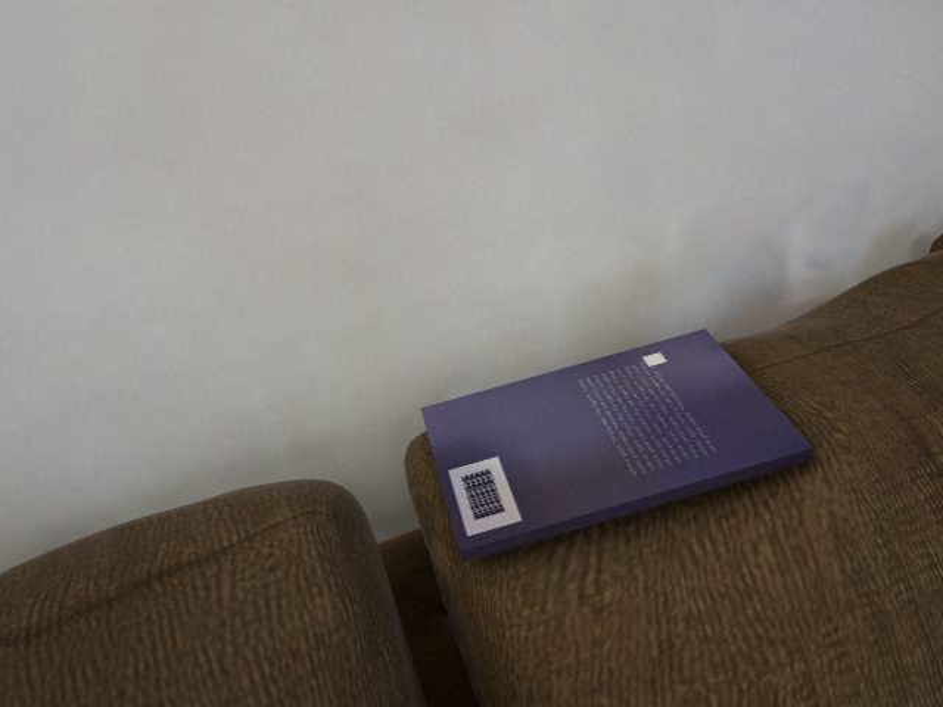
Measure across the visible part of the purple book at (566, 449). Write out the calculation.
Actual size ≈ 22.9 cm
Endpoints: (442, 485), (764, 393)
Size in the image = √((764 − 442)² + (485 − 393)²) = 335 px
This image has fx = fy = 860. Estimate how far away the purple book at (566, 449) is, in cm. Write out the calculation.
Depth = focal length × actual size ÷ size in the image = 860 × 22.9 ÷ 335 = 58.8 cm
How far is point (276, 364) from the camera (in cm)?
71.0
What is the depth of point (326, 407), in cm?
73.5
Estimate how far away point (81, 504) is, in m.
0.690
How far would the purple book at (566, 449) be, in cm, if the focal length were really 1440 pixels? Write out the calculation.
Depth = focal length × actual size ÷ size in the image = 1440 × 22.9 ÷ 335 = 98.4 cm
